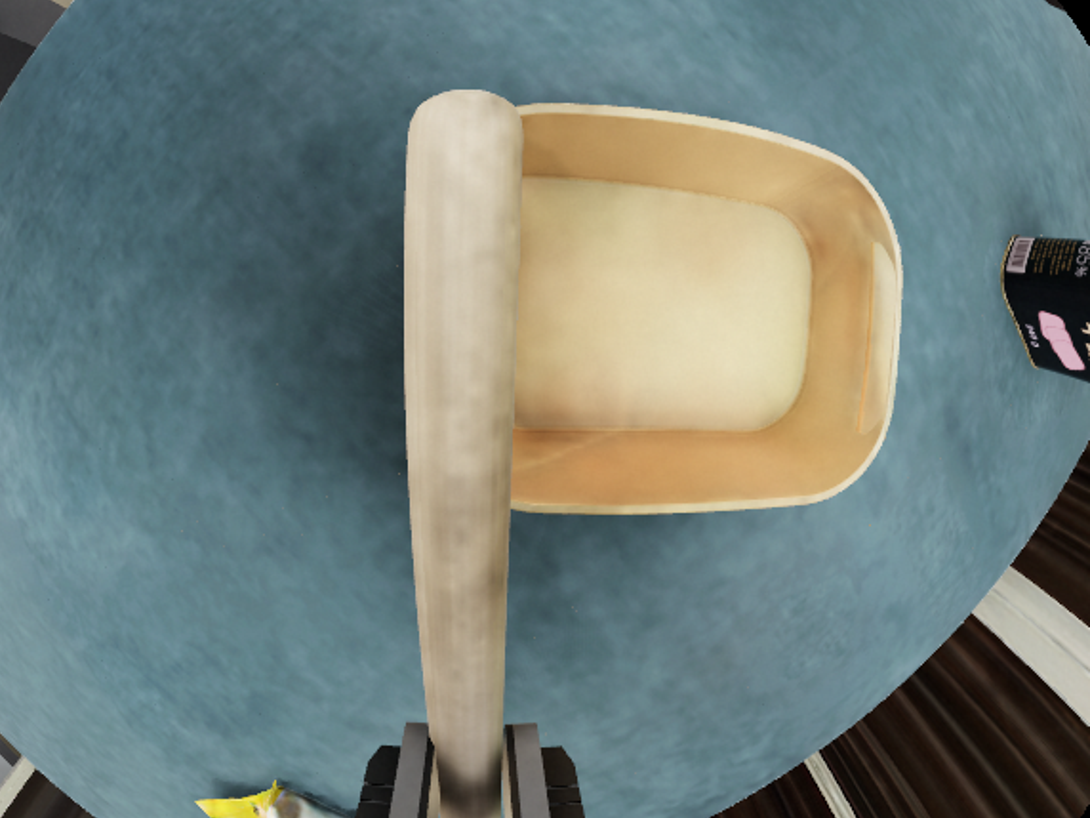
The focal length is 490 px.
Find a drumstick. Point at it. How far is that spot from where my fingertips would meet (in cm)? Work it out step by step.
Where the fingertips would meet: pixel (471, 771), depth ≈ 8.7 cm
Drumstick: pixel (464, 542), depth ≈ 6.6 cm
Ahead = object depth - fingertip depth = 6.6 - 8.7 = -2.1 cm
Right of the fingertips ≈ 0.0 cm
Down from the fingertips ≈ -5.7 cm
Total distance = √(ahead² + right² + down²) = √((-2.1)² + 0.0² + (-5.7)²) = 6.1 cm
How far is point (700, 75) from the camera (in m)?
0.152
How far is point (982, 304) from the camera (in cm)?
17.2
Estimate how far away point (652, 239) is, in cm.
16.6
